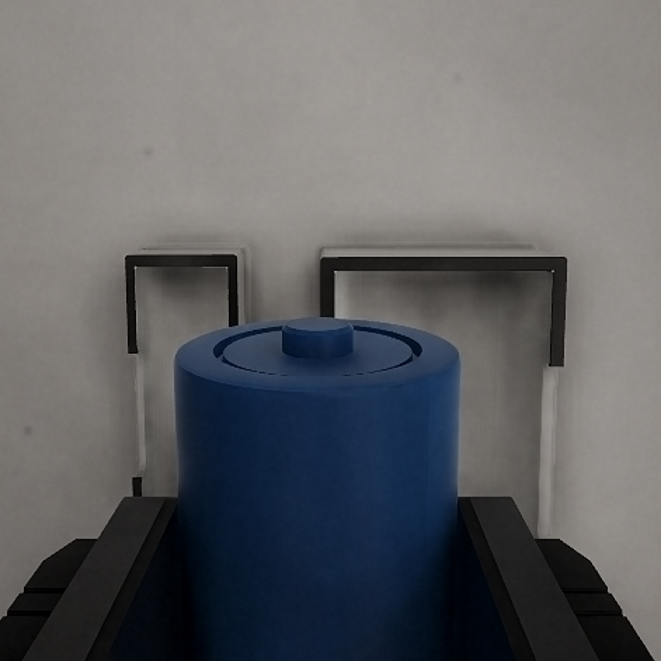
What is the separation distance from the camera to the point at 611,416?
14.9cm

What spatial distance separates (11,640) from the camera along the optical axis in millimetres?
74

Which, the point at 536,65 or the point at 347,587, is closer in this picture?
the point at 347,587

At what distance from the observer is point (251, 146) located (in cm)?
14.0

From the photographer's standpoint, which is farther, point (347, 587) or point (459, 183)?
point (459, 183)

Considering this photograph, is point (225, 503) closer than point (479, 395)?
Yes

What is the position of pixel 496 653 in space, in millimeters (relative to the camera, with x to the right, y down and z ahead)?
(15, 29, 72)

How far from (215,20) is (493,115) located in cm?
5.2

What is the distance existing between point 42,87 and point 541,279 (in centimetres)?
9.2

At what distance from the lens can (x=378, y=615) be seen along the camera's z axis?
0.083m

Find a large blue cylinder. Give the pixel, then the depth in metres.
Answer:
(281, 599), 0.082 metres

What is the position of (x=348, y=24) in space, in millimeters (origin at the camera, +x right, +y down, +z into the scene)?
(3, -54, 136)

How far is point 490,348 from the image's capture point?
0.142 metres

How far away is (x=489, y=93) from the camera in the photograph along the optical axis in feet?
0.454

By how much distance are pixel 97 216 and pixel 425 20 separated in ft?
0.223

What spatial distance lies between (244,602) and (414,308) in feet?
0.240

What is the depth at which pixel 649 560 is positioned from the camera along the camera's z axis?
155 millimetres

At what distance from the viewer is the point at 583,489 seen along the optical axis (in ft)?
0.498
